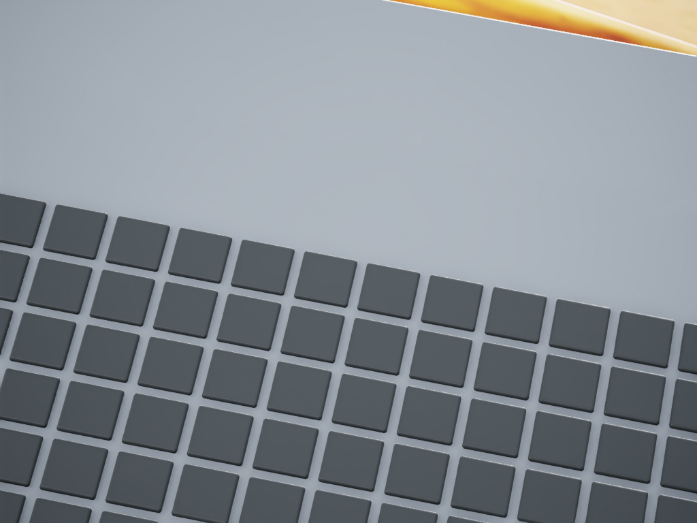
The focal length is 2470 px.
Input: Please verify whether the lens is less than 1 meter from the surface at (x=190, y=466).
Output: Yes
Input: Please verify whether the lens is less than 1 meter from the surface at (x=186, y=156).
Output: Yes
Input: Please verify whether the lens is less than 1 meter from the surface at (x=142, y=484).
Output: Yes
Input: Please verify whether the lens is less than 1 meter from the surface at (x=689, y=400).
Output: Yes
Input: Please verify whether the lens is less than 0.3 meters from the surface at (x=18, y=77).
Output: No
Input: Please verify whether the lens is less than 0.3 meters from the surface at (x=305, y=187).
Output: No
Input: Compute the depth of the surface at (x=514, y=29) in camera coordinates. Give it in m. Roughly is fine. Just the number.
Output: 0.76
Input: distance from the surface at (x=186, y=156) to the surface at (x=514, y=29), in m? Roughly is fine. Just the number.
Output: 0.11
